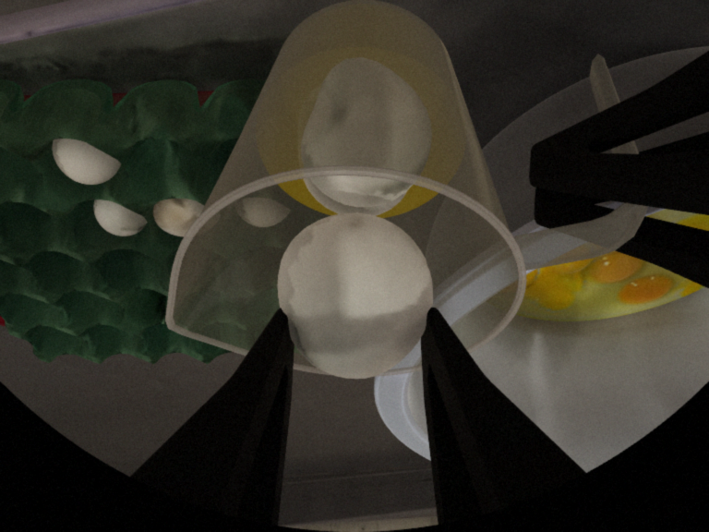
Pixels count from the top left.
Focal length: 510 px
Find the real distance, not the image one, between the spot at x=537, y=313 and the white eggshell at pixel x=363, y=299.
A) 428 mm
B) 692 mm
A) 428 mm
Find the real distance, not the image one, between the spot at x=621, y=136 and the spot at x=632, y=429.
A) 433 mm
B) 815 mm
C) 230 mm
A) 433 mm
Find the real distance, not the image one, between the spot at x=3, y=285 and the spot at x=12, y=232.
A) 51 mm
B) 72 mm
B) 72 mm
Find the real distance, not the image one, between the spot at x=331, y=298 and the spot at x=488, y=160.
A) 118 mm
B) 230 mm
B) 230 mm
